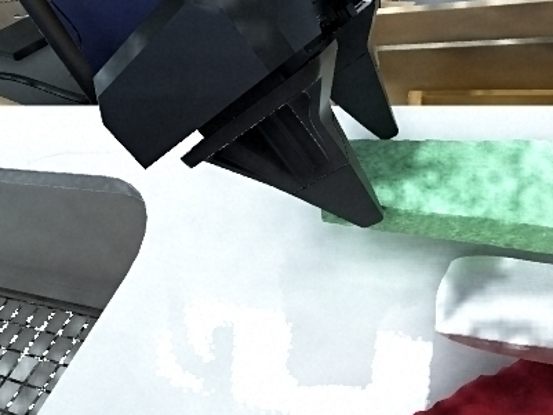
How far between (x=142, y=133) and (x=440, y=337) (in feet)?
0.45

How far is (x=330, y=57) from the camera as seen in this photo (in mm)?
108

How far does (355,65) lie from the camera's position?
209 millimetres

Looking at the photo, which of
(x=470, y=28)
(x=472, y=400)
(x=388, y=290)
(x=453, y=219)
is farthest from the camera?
(x=470, y=28)

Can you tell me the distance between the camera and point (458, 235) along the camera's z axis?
156mm

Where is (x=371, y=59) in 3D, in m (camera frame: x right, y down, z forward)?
(0.055, -0.083, 0.204)

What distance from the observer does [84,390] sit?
185 millimetres

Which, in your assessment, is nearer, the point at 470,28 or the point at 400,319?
the point at 400,319

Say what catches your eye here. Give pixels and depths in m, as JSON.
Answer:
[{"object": "green sponge", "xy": [537, 201], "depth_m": 0.149}]

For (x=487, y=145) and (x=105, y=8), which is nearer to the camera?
(x=487, y=145)

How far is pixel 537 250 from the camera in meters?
0.15

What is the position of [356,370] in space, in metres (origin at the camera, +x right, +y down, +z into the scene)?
(0.034, 0.067, 0.156)

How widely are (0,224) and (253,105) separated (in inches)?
18.26

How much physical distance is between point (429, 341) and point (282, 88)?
0.12 metres

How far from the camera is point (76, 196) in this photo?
343 mm

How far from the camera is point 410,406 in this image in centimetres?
14.2

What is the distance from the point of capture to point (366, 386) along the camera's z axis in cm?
15.1
